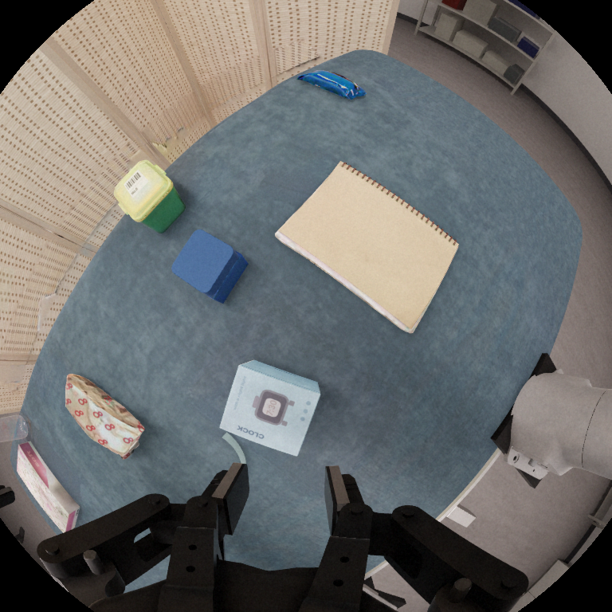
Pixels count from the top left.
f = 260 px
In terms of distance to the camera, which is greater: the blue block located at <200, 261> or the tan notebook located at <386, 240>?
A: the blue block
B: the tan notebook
B
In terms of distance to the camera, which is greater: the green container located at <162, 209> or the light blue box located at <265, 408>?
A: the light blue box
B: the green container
B
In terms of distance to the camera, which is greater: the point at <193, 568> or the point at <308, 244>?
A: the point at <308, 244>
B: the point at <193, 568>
A
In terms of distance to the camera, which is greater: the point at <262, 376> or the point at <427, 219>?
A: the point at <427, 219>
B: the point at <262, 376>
A
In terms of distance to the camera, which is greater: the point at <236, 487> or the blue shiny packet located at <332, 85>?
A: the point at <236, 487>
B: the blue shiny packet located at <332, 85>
B
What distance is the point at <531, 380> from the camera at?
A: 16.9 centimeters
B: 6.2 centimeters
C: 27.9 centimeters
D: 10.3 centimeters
C
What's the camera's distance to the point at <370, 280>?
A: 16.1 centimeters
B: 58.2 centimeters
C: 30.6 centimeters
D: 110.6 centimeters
C
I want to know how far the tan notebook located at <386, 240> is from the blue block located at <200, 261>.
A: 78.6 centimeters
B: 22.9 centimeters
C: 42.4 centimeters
B
